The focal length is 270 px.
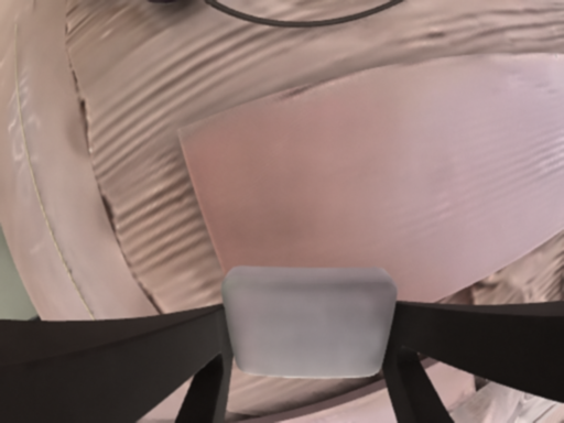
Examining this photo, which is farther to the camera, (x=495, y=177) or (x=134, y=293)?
(x=134, y=293)

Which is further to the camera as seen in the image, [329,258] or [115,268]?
[115,268]

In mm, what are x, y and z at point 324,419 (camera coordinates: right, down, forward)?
(25, 121, 122)

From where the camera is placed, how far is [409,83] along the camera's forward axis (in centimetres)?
9.9

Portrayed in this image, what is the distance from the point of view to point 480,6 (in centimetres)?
9.6

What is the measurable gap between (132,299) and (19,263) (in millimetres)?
126

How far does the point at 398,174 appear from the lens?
105mm

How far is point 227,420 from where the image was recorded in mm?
144

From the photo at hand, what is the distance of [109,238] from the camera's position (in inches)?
5.19

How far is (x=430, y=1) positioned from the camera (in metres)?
0.100

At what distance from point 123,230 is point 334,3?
0.535ft

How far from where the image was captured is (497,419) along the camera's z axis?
0.094 m

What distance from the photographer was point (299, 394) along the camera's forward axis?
134 millimetres

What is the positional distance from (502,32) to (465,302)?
0.546 feet

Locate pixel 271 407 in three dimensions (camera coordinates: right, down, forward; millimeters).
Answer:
(-7, 123, 137)

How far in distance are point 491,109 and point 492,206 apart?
0.048m
